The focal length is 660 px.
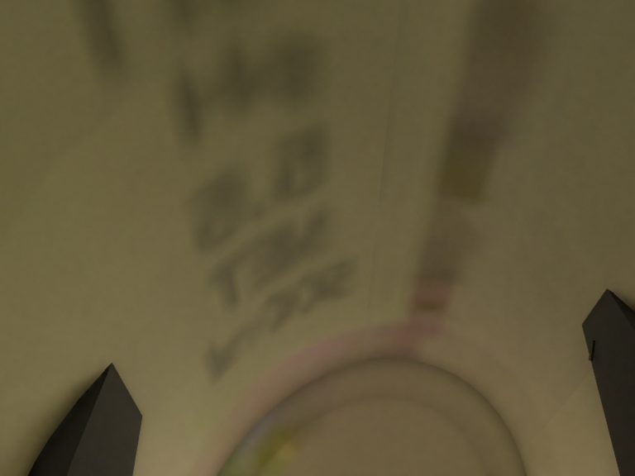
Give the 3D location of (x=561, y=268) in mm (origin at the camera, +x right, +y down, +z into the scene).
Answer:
(32, 4, 87)

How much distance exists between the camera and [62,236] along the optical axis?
53mm

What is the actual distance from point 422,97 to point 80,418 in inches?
1.91

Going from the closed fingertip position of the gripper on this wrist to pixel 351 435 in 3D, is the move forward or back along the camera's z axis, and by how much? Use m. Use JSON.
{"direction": "forward", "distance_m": 0.030}

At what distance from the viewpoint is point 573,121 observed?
71 mm

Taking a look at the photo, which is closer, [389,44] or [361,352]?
[389,44]

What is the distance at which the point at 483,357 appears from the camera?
117 millimetres

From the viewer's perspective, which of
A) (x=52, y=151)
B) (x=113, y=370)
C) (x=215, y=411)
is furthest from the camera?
(x=215, y=411)

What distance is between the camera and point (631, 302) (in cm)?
7.7

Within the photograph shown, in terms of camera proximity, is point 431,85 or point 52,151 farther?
point 431,85

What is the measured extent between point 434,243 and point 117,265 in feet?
0.165

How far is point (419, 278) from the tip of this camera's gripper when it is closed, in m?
0.018

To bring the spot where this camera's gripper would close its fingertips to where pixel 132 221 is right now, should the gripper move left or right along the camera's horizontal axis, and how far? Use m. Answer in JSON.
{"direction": "left", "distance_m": 0.024}

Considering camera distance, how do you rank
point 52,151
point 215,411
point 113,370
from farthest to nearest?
point 215,411 → point 113,370 → point 52,151

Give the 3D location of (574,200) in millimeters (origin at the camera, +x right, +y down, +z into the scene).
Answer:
(31, -4, 78)

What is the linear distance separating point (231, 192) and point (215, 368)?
0.034 metres

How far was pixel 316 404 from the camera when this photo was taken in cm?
12.3

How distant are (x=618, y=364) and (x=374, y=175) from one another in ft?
0.120

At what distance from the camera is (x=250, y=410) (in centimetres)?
11.5

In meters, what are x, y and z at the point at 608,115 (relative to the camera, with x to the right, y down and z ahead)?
(0.030, -0.013, 0.068)

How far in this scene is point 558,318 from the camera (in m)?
0.093

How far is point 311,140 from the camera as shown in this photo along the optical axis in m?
0.074

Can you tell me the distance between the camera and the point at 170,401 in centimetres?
8.7

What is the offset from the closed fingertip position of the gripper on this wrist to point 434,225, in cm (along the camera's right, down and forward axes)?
(1.0, -0.6, 0.3)

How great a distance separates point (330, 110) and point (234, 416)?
6.2 centimetres
